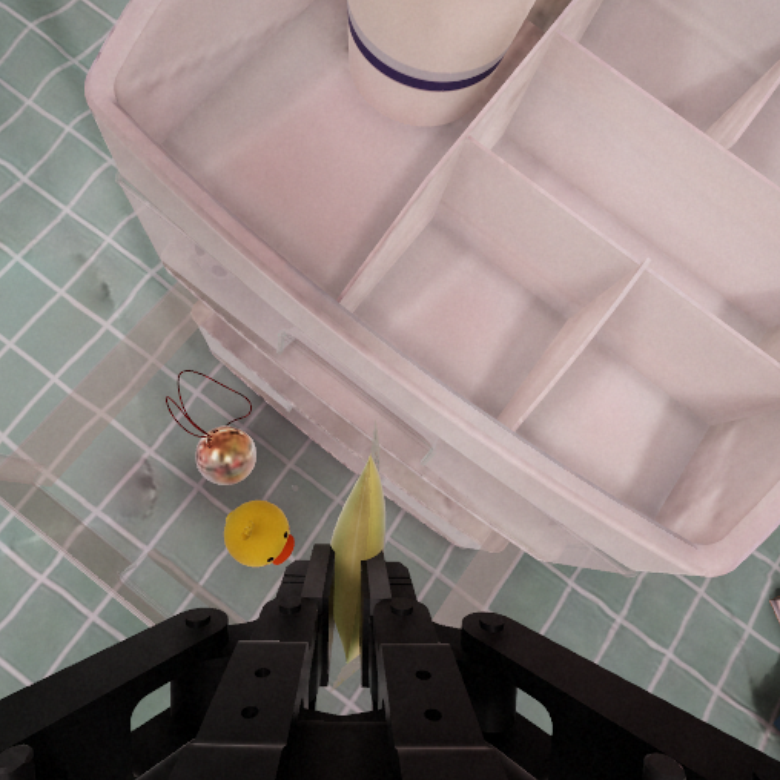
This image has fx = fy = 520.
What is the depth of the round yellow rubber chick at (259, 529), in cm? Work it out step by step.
True size ≈ 3.0 cm
Endpoints: (259, 500), (259, 566)
Apparent size = 566 - 500 = 66 px
Depth = focal length · true size / apparent size = 520 · 3.0 / 66 = 23.6 cm
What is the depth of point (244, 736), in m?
0.068
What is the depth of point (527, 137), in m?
0.183
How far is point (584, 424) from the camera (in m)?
0.169
